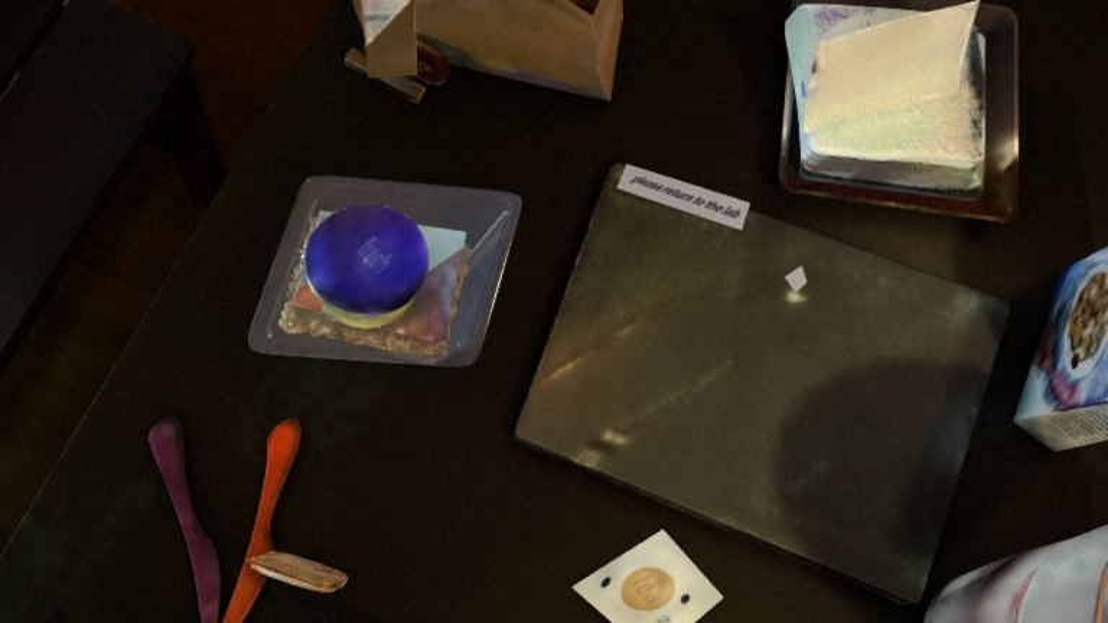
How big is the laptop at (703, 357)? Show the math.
Actual size ≈ 38.5 cm
Edges: (561, 303), (964, 456)
Size in pixels = sqrt((964 - 561)^2 + (456 - 303)^2) = 431 px
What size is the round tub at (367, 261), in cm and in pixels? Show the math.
Actual size ≈ 9.4 cm
Edges: (304, 261), (428, 261)
Size in pixels = 428 - 304 = 124 px
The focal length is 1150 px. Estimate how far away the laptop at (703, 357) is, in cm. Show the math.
Depth = focal length * actual size / size in pixels = 1150 * 38.5 / 431 = 102.7 cm
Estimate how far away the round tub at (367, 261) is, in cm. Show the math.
Depth = focal length * actual size / size in pixels = 1150 * 9.4 / 124 = 87.2 cm
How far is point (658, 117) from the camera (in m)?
1.100
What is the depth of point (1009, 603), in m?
0.824
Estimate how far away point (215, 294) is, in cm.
99.2
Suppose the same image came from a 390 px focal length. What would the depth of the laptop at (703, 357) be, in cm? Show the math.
Depth = focal length * actual size / size in pixels = 390 * 38.5 / 431 = 34.8 cm
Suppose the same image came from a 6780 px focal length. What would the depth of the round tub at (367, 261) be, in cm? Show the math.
Depth = focal length * actual size / size in pixels = 6780 * 9.4 / 124 = 514.0 cm
